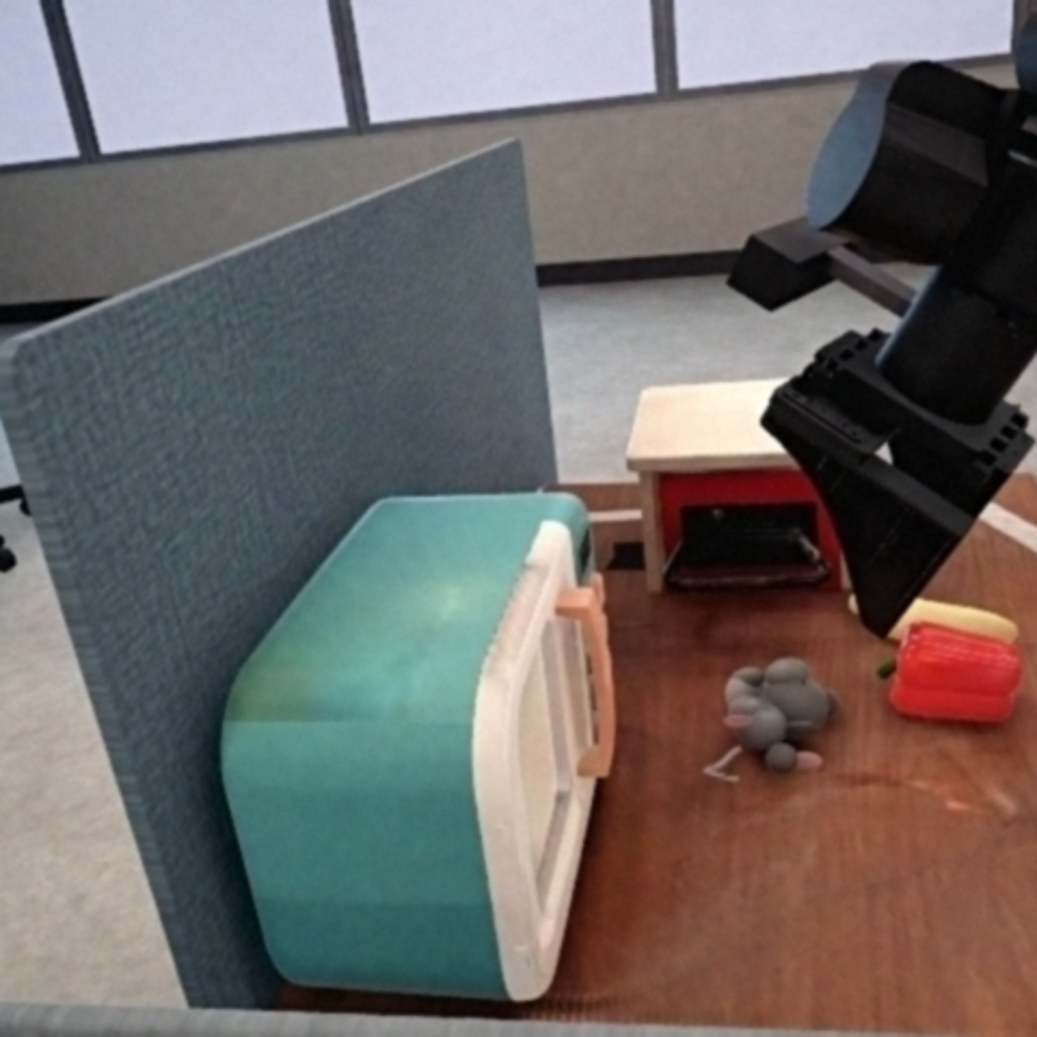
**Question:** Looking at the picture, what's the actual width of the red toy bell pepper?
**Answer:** Approximately 0.062 m

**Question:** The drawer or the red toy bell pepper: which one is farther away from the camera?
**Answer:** The drawer

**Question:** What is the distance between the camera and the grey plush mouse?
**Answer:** Approximately 0.538 m

